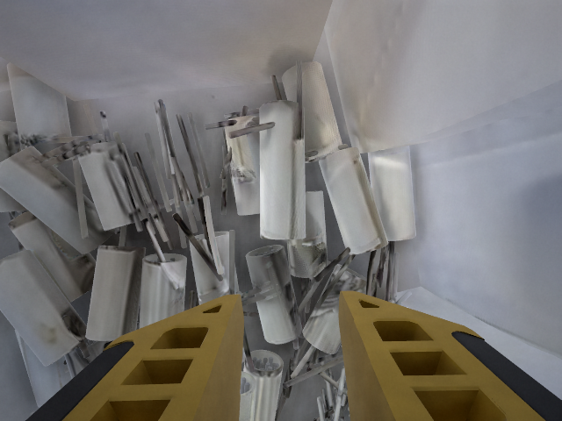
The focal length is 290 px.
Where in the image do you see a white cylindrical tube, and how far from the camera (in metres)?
[285, 114], 0.120 metres

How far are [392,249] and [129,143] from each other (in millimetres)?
148

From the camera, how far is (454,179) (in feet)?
0.389

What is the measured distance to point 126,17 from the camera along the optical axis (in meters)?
0.090

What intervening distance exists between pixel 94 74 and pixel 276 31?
0.080 metres

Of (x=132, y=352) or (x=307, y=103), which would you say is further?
(x=307, y=103)

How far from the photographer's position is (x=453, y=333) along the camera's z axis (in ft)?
0.205

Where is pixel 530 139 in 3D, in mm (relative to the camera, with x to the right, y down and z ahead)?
(75, -21, 86)

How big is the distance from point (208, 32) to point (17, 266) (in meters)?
0.125

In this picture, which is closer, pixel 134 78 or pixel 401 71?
pixel 401 71

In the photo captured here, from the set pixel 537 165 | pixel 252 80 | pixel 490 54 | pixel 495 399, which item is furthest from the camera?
pixel 252 80

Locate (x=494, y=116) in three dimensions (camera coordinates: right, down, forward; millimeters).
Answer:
(61, -27, 82)

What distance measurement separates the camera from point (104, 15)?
8.8cm

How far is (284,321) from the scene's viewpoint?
0.141 metres

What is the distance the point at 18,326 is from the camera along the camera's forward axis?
0.122 meters

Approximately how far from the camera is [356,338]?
6.7cm

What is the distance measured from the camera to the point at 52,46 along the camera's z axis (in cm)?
10.0

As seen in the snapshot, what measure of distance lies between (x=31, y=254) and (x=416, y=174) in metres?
0.187
